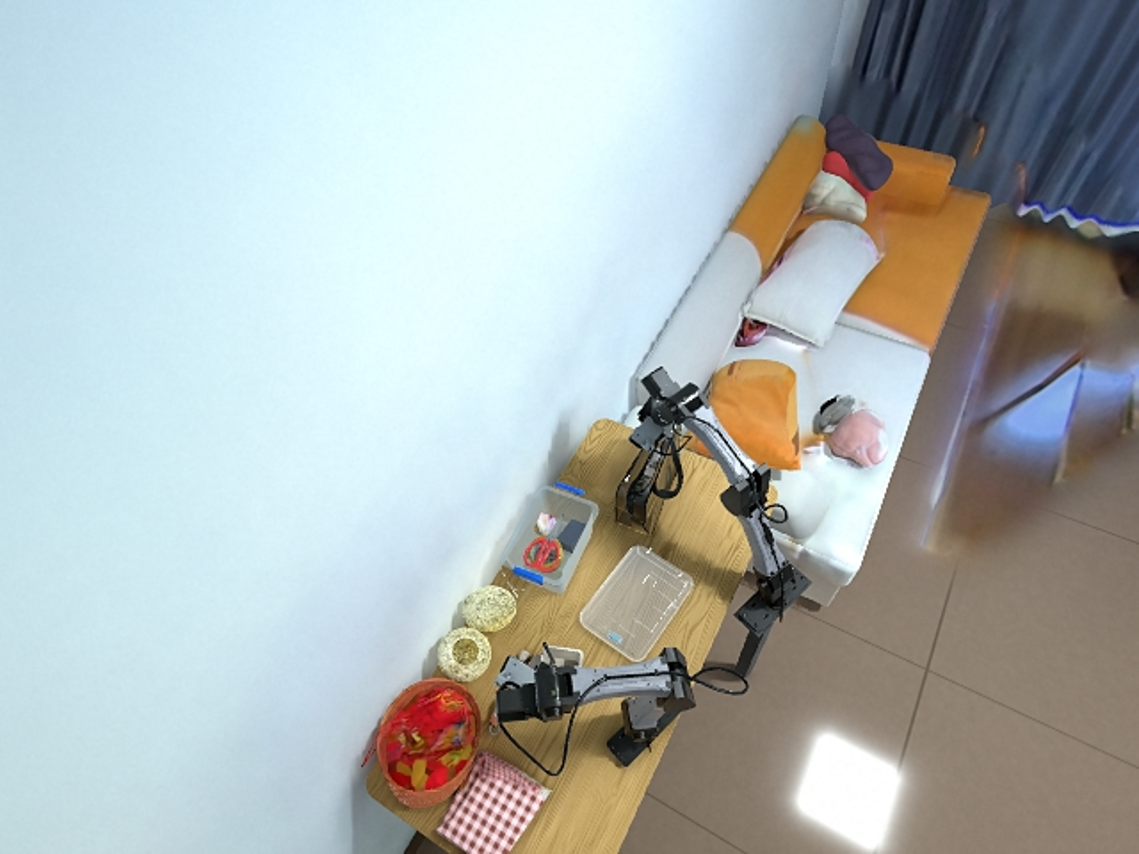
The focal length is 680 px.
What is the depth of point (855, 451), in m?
2.25
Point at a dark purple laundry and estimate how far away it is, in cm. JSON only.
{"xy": [864, 168], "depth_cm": 282.2}
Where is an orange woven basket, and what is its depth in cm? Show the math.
Pixel: (404, 796)
Edge pixels: (382, 719), (471, 763)
Size in pixels = sqrt((471 - 382)^2 + (763 - 719)^2) = 99 px
Actual size: about 23.9 cm
Depth = focal length * actual size / size in pixels = 680 * 23.9 / 99 = 164.2 cm
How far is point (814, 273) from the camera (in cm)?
264.8
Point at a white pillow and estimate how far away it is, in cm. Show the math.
Pixel: (835, 251)
Edge pixels: (779, 257), (846, 301)
Size in pixels = sqrt((846 - 779)^2 + (301 - 257)^2) = 80 px
Actual size: about 31.2 cm
Depth = focal length * actual size / size in pixels = 680 * 31.2 / 80 = 265.2 cm
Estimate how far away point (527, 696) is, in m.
1.24
